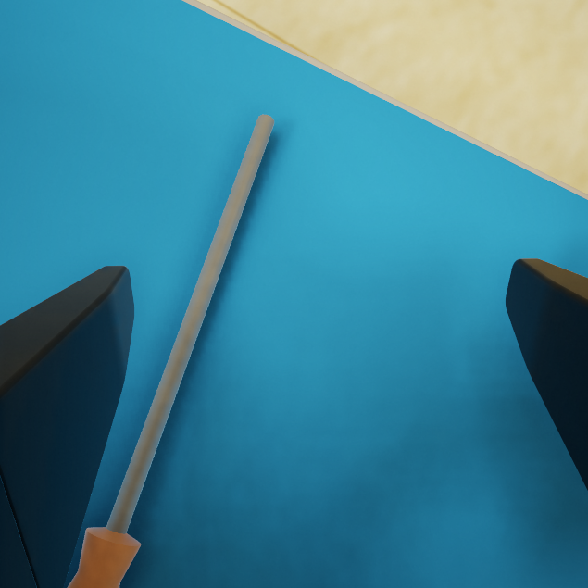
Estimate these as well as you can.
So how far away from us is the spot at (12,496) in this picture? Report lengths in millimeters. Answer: ~68 mm
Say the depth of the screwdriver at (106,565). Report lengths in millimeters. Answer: ~121 mm
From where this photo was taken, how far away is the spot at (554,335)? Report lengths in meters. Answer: ~0.099 m
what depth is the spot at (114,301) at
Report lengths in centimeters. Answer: ~9.8 cm
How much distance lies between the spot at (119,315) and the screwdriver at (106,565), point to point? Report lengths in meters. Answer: ~0.055 m
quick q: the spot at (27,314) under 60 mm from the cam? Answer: Nope
